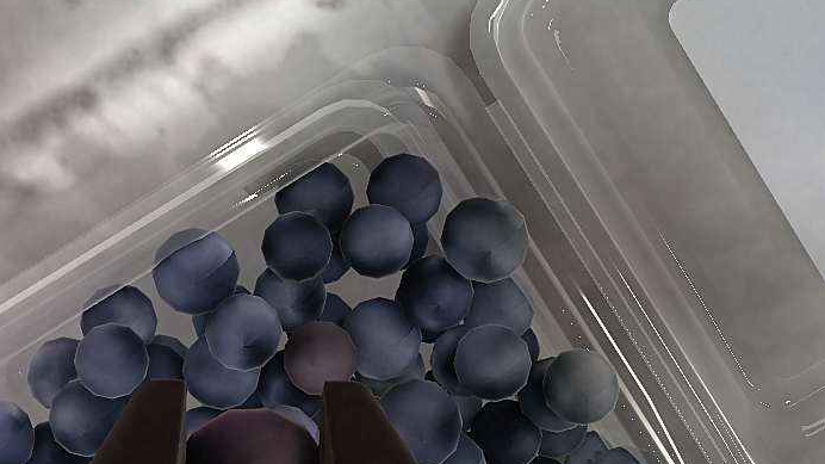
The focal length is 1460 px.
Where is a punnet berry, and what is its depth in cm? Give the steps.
Position in the image: (380, 241)
Opposite edges: (350, 214), (402, 267)
Size in pixels = sqrt((402 - 350)^2 + (267 - 214)^2) = 74 px
Real size: about 1.3 cm
Depth = focal length * real size / size in pixels = 1460 * 1.3 / 74 = 25.6 cm
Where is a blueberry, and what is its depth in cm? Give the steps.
Position in the image: (306, 344)
Opposite edges: (287, 373), (350, 339)
Size in pixels = sqrt((350 - 287)^2 + (373 - 339)^2) = 72 px
Real size: about 1.2 cm
Depth = focal length * real size / size in pixels = 1460 * 1.2 / 72 = 24.3 cm
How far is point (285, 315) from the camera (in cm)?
25.5
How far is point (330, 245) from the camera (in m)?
0.250
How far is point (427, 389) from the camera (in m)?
0.248
